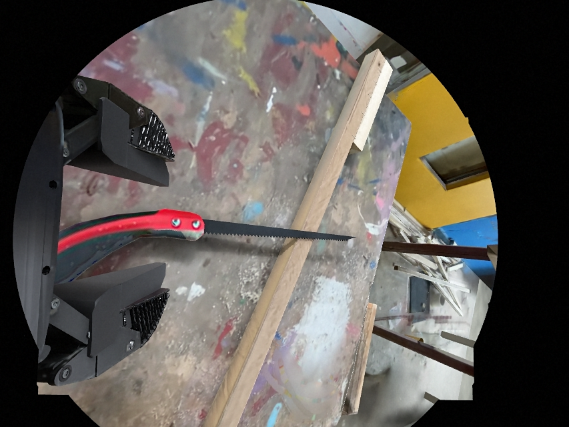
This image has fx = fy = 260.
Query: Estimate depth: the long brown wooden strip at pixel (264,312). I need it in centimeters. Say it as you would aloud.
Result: Thirty-one centimetres
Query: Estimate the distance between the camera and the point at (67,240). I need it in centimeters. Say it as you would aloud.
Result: Twenty centimetres
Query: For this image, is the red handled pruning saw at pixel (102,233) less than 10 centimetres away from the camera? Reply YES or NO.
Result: NO
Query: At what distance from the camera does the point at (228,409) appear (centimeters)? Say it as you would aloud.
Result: Twenty-eight centimetres
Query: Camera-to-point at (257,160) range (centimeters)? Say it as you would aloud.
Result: Thirty-three centimetres
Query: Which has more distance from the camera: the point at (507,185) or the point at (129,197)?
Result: The point at (129,197)
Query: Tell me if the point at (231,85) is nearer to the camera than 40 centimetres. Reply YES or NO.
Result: YES
